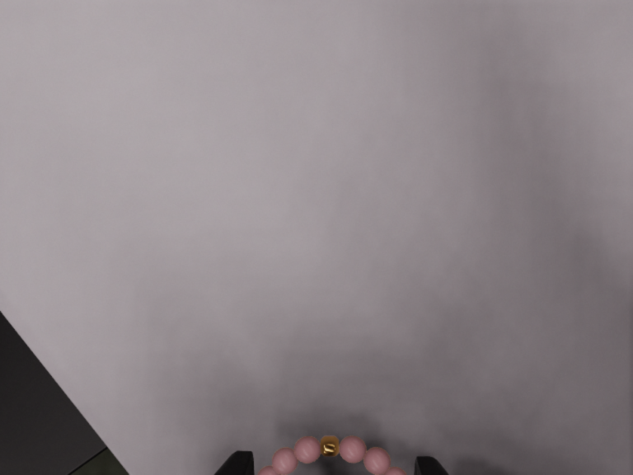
Quick check: how far is pixel column 151, row 4 from the pink bead bracelet at column 380, row 459? Measure in centimeters. No need to be exact.
=> approx 8cm
What distance separates the pink bead bracelet at column 380, row 459 from the camera? Measure in centimeters. No need to be exact.
=> I'd estimate 11cm.
How far does pixel column 50, row 173 lie from the point of view of this shot? Measure in centimeters. No need to be exact.
=> Roughly 12cm from the viewpoint.
